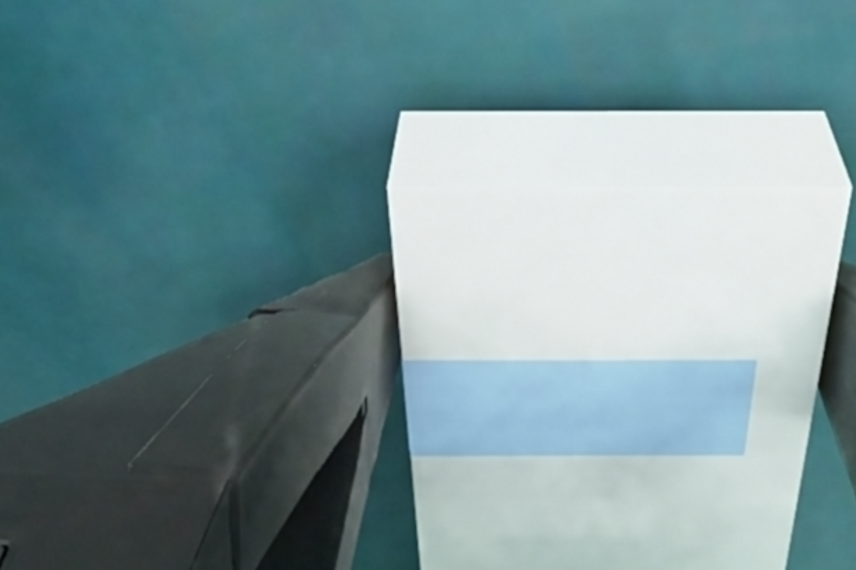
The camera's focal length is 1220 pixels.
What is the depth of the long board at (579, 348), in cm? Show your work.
True span ≈ 5.2 cm
Edge pixels: (402, 348), (823, 348)
Apparent span = 823 - 402 = 421 px
Distance from the camera = focal length * true span / apparent span = 1220 * 5.2 / 421 = 15.1 cm
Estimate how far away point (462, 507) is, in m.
0.167
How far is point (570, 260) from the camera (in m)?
0.142
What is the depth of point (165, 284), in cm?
18.6
